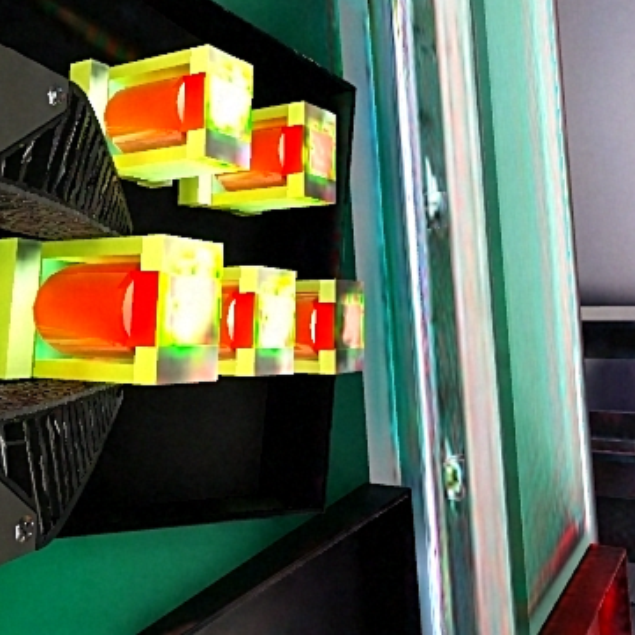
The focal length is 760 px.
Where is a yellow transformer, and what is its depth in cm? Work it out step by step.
Location: (94, 303)
Edge pixels: (97, 381), (103, 237)
Apparent size = √((103 - 97)² + (381 - 237)²) = 144 px
Real size ≈ 3.2 cm
Distance from the camera = focal length · real size / apparent size = 760 · 3.2 / 144 = 16.9 cm
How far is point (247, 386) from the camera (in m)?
0.29
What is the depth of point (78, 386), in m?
0.17
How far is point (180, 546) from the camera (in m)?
0.26
